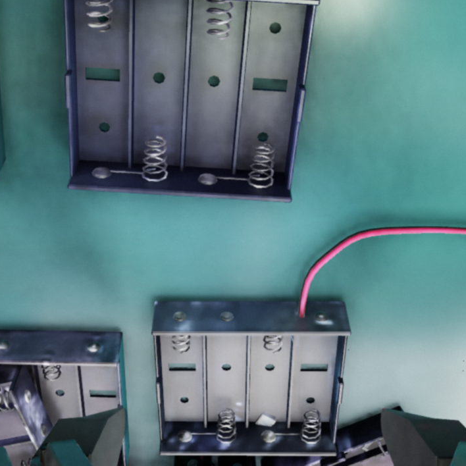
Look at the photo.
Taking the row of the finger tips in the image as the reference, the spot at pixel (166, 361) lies above it.
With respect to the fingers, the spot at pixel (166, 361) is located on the left.
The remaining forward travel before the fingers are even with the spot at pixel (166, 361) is 4.2 cm.
